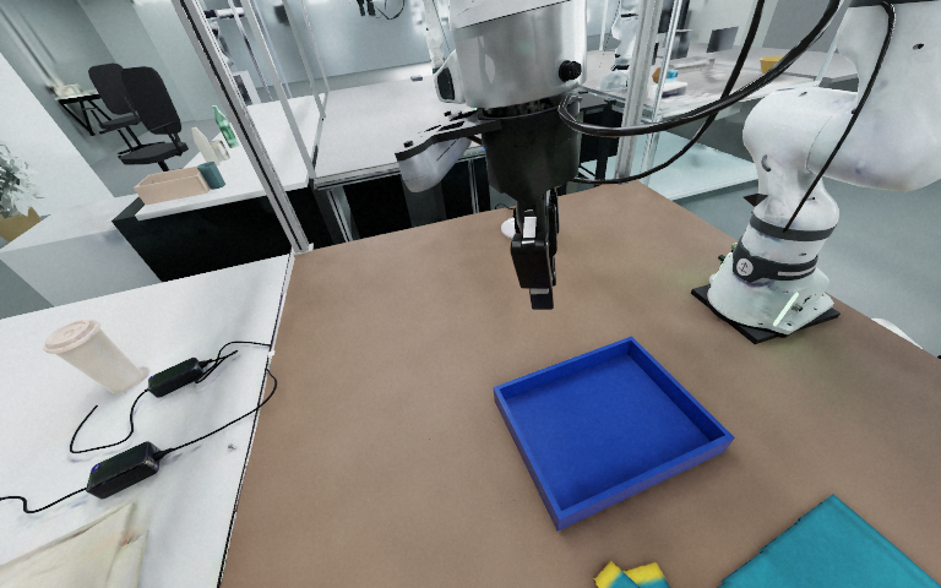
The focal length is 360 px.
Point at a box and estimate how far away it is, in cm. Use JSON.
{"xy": [618, 452], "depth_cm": 54.9}
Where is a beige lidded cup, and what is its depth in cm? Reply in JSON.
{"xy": [75, 339], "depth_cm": 66.9}
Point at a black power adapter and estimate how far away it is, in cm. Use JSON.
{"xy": [136, 462], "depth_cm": 59.3}
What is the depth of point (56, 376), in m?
0.819
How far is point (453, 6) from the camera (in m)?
0.219
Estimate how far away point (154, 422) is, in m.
0.694
